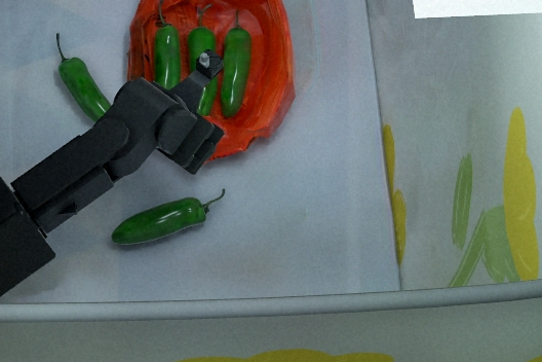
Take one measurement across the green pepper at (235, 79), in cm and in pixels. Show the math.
Physical size: about 13.0 cm
Edges: (233, 116), (239, 25)
Apparent size = sqrt((239 - 233)^2 + (116 - 25)^2) = 91 px
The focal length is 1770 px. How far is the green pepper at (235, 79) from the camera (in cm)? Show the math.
Distance = focal length * physical size / apparent size = 1770 * 13.0 / 91 = 252.9 cm
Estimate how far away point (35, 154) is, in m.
2.37
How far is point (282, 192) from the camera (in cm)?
237.7
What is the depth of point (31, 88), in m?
2.40
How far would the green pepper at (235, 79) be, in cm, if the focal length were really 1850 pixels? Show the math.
Distance = focal length * physical size / apparent size = 1850 * 13.0 / 91 = 264.3 cm
